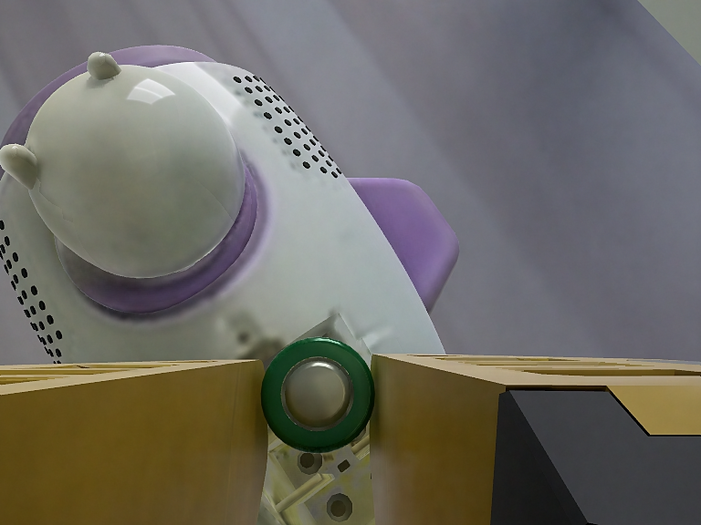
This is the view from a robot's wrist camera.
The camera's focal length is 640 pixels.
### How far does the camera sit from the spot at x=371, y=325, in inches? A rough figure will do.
5 in

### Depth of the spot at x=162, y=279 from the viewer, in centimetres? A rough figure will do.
13 cm

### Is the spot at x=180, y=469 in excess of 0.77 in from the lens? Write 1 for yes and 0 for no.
1

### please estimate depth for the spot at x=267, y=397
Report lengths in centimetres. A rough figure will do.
8 cm

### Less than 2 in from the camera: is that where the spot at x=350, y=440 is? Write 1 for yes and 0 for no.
0

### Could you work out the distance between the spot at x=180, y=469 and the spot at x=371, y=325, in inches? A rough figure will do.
3 in

